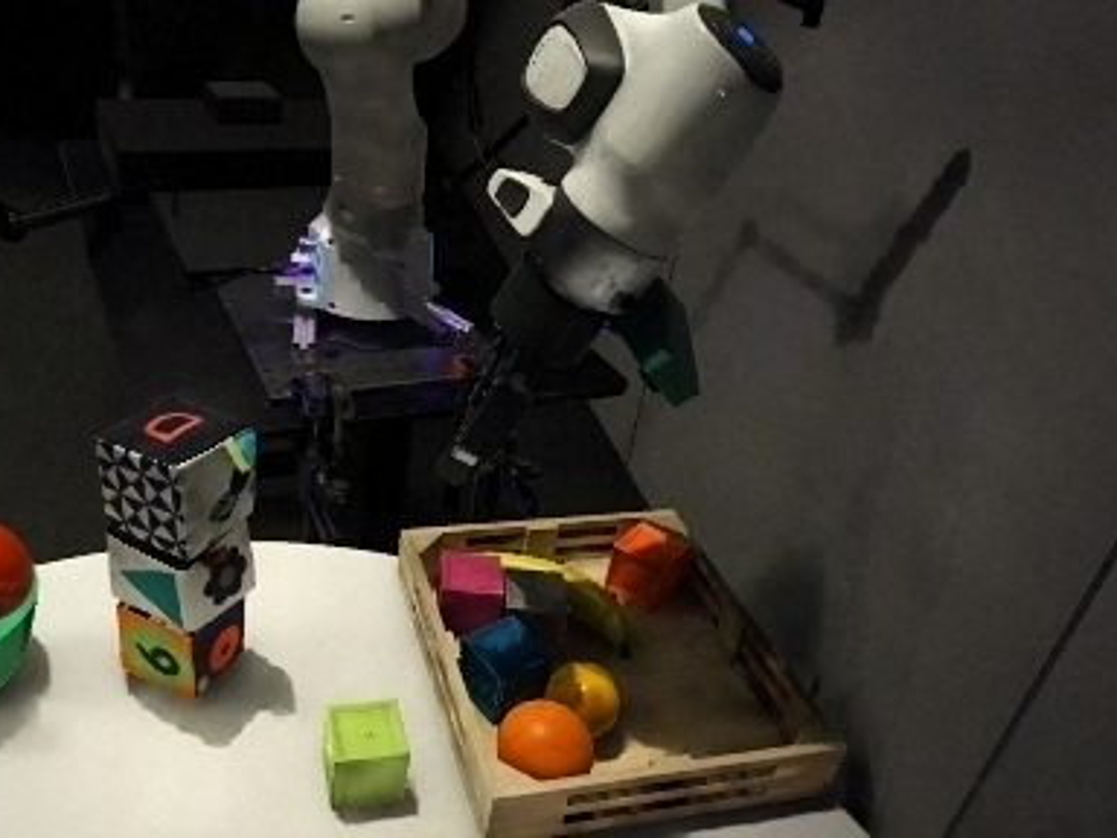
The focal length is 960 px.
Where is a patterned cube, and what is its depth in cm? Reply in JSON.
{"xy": [158, 583], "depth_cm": 70.3}
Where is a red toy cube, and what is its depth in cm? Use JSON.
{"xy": [653, 557], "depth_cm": 89.1}
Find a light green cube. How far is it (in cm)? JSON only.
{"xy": [367, 737], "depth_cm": 69.1}
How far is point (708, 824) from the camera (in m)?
0.710
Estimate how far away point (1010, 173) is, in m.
1.221
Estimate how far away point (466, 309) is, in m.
1.346
